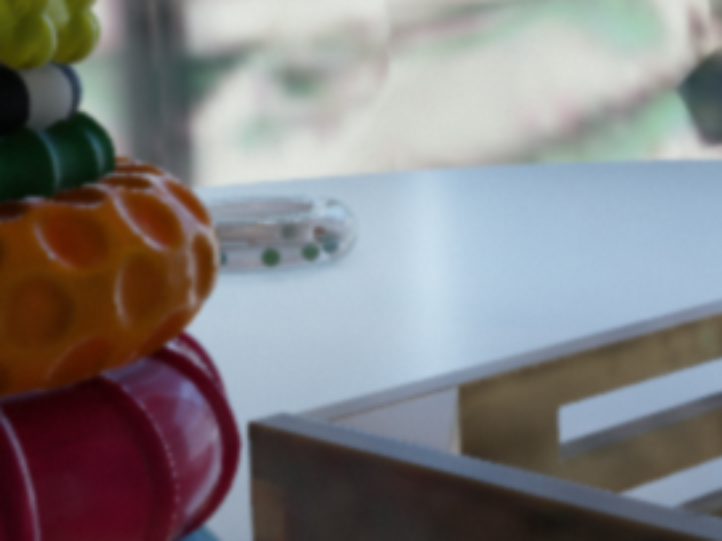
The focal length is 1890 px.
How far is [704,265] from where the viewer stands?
2.340ft

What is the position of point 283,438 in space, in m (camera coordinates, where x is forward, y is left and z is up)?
(0.300, 0.012, -0.026)

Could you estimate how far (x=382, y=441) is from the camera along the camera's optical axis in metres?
0.292

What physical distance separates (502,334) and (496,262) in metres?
0.130

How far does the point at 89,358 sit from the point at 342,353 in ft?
1.197

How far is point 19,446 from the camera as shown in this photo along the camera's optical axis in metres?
0.220

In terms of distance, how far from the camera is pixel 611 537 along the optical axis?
0.252 metres

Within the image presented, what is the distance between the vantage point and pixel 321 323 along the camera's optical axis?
0.636 metres

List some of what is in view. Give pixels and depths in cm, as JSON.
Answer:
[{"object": "clear ring", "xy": [262, 246], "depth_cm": 72.1}]

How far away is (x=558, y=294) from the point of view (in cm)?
66.9

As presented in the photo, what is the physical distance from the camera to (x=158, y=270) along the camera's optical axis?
0.757 feet

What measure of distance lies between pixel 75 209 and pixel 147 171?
31 mm

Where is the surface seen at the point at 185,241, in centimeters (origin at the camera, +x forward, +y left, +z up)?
(23.8, 2.2, 0.4)

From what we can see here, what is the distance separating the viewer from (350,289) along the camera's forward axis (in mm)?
695
